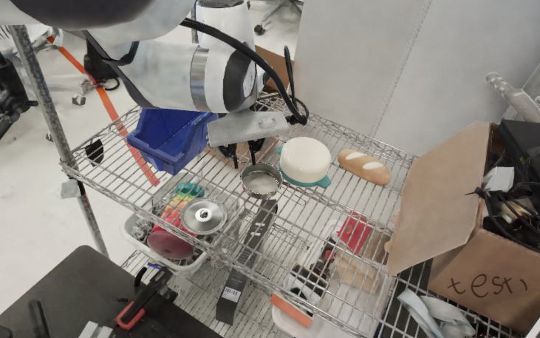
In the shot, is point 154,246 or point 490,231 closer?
point 490,231

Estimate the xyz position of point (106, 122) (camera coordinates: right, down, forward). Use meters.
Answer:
(-0.879, -0.249, 2.026)

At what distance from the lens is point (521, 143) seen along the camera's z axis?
0.709 metres

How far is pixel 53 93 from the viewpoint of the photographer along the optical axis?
7.016 ft

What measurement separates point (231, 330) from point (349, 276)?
48.9 cm

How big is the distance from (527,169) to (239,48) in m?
0.529

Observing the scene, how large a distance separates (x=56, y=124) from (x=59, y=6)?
2.437ft

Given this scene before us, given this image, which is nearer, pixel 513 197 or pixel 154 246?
pixel 513 197

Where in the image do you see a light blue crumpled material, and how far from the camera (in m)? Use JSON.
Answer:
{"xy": [459, 329], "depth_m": 0.702}

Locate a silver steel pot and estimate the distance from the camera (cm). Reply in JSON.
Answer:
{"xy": [266, 186], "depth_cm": 89.2}

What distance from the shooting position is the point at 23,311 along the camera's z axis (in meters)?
0.607

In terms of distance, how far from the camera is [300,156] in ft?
2.923

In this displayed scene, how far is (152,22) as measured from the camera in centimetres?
31.8

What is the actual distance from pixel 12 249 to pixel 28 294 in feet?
3.413

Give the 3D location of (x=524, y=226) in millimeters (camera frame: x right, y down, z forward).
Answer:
(445, 101, 658)

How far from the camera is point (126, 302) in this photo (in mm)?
631

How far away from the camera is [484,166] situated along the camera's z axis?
0.716 metres

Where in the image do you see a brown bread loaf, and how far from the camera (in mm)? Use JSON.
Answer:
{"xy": [359, 161], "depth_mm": 917}

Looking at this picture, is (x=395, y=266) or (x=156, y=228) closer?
(x=395, y=266)

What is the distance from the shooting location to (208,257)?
1.407 metres
